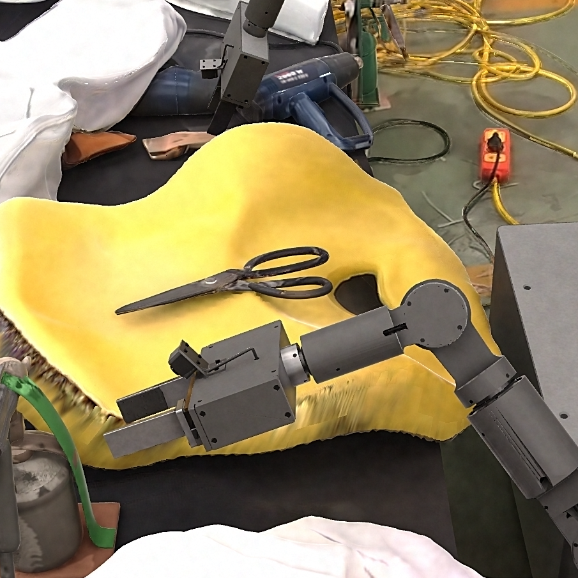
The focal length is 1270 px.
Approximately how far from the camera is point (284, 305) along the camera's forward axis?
4.998 ft

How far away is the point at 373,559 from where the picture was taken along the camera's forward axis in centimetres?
124.4

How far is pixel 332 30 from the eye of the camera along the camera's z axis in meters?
2.286

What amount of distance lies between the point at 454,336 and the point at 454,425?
1.053 feet

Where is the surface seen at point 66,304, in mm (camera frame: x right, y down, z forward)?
(-259, 19, 1475)

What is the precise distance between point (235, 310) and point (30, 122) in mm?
467

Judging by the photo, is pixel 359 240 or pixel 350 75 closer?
pixel 359 240

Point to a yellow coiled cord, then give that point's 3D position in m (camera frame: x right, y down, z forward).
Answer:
[476,80], at (0.411, -0.457, 2.789)

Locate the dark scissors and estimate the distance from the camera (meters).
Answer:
(216, 286), 1.506 meters

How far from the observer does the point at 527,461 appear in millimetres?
1139

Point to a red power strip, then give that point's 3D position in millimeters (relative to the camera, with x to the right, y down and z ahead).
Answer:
[497,159], at (409, -253, 2502)

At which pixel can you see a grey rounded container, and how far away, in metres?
(16, 517), 1.199 metres

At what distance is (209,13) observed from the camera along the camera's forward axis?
2350mm

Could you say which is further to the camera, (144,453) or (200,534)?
(144,453)

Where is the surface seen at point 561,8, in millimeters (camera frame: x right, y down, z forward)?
(655, -675, 3073)

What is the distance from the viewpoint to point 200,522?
1387mm

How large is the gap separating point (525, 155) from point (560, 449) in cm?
150.8

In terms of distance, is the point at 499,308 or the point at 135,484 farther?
the point at 499,308

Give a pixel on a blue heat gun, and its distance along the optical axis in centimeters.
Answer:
(319, 82), 204.5 centimeters

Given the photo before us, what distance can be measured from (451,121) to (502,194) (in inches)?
11.24

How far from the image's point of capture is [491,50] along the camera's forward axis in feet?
9.485

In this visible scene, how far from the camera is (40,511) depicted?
1.271 meters
